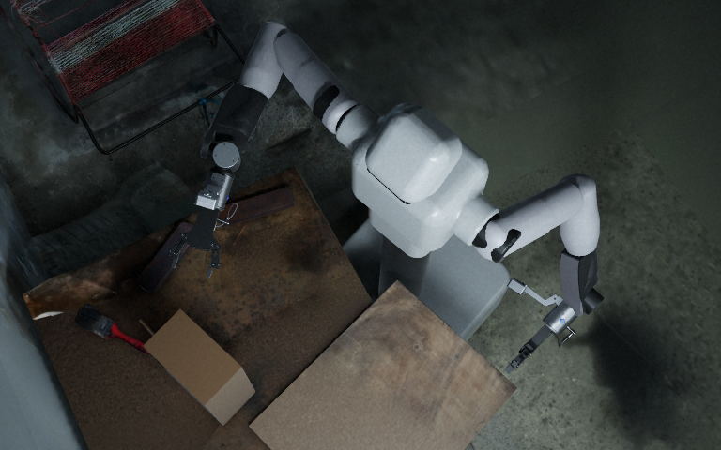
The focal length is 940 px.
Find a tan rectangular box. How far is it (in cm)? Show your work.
Location: (183, 340)
Endpoints: (183, 386), (221, 346)
Apparent size = √((221 − 183)² + (386 − 346)²) = 55 px
Real size ≈ 11.7 cm
Distance = focal length × real size / apparent size = 940 × 11.7 / 55 = 200.0 cm
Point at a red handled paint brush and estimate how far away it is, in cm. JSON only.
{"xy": [90, 313], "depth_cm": 241.4}
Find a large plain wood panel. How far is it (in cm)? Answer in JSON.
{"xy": [390, 405], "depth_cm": 233.1}
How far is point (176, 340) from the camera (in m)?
2.091
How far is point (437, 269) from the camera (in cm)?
292.8
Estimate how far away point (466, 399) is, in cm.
233.6
